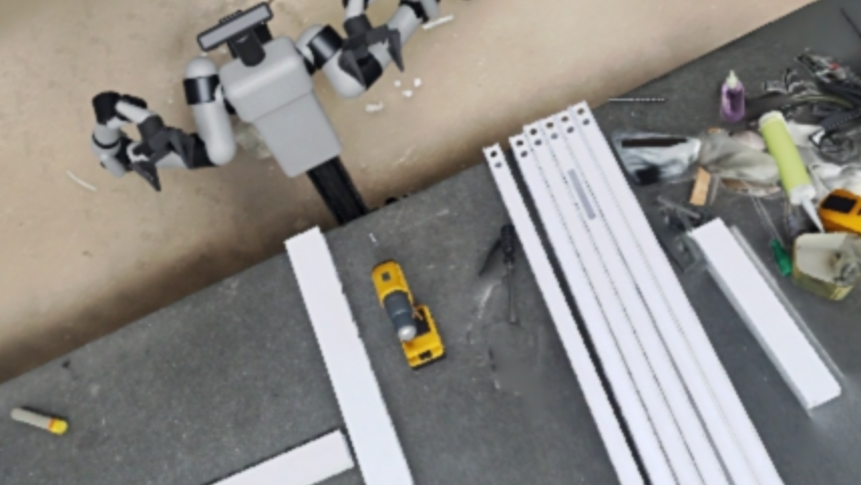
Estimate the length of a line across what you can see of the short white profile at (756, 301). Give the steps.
Real size ~ 42.1 cm
Edges: (703, 225), (825, 400)
Apparent size = sqrt((825 - 703)**2 + (400 - 225)**2) = 213 px
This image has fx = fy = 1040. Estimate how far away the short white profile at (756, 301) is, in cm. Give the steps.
Depth = focal length * real size / apparent size = 1040 * 42.1 / 213 = 205.6 cm
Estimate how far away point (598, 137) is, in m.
2.261
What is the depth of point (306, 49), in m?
2.440
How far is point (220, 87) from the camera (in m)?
2.453
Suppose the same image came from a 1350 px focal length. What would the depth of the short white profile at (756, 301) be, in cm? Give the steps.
Depth = focal length * real size / apparent size = 1350 * 42.1 / 213 = 266.8 cm
